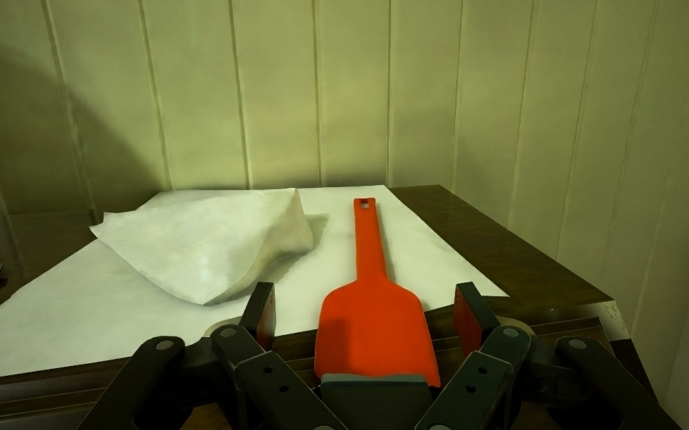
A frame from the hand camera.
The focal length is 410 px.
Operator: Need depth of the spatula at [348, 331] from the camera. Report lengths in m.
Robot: 0.206 m
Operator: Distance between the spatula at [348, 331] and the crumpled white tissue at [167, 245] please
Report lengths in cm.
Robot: 16.6 cm
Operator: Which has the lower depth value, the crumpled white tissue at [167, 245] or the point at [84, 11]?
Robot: the crumpled white tissue at [167, 245]
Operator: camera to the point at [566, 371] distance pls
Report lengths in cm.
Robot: 12.7 cm
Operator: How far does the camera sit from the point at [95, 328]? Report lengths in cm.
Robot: 22.7 cm
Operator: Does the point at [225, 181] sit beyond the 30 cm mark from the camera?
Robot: yep
